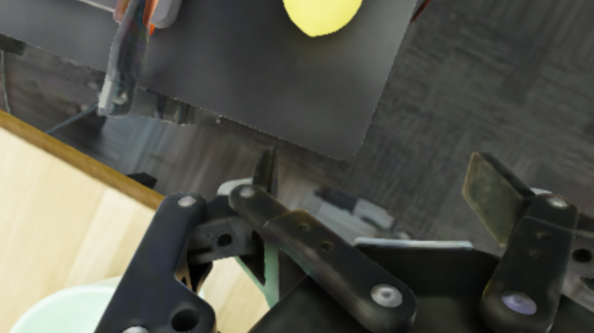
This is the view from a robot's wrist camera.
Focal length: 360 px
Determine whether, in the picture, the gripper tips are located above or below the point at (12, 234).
The gripper tips appear above the point at (12, 234) in the picture.
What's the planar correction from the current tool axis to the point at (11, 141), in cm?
Move 26.3 cm left and 4.0 cm down.
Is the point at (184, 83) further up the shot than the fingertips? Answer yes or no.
Yes.
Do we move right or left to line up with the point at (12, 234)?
The point at (12, 234)? left.
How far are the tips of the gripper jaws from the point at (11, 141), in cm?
About 28.3 cm straight-line.
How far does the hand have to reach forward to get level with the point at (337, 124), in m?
About 0.085 m.
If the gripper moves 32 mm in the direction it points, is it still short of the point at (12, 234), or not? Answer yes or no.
yes
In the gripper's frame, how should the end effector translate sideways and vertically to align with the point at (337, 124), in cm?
Go 0.5 cm left and 1.5 cm down.
